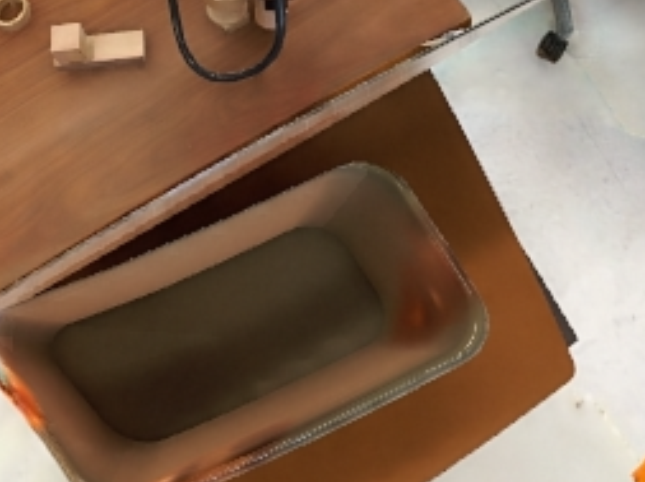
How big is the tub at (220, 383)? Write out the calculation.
Real span ≈ 40.9 cm
Edge pixels: (33, 428), (450, 252)
Span in the image = √((450 - 33)² + (428 - 252)²) = 453 px
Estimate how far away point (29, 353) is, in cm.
70.9
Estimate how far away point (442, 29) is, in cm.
69.3
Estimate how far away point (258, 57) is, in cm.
68.0
